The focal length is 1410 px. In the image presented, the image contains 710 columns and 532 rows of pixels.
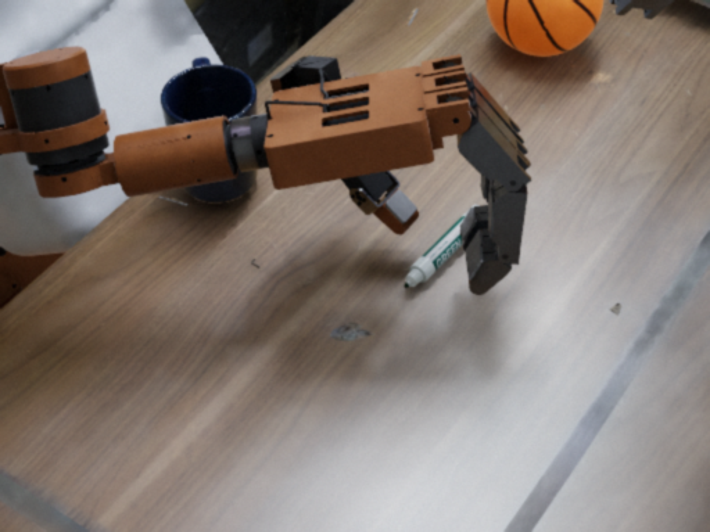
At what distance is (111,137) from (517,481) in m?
0.727

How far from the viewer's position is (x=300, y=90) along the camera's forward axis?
3.739ft

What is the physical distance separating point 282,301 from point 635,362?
0.990 ft

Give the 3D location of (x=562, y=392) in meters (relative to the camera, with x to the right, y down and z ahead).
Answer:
(0.167, 0.102, 1.137)

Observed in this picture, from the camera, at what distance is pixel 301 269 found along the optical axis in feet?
4.054

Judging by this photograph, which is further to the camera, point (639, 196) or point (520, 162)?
point (639, 196)

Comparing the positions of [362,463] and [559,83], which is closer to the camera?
[362,463]

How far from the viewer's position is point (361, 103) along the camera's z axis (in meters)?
1.120

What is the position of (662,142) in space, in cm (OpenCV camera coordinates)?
(29.2, -11.8, 134.0)

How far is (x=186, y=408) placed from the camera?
1134 mm

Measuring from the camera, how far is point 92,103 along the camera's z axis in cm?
109.3

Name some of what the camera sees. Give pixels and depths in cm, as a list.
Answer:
- green marker [448, 240]: 123.1 cm

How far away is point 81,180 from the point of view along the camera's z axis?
43.10 inches

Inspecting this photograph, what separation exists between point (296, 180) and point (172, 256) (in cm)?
23.0

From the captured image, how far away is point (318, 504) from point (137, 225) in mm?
347

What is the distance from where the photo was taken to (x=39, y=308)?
1.211 metres

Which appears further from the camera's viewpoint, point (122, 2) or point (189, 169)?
point (122, 2)

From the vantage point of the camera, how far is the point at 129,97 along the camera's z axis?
1618mm
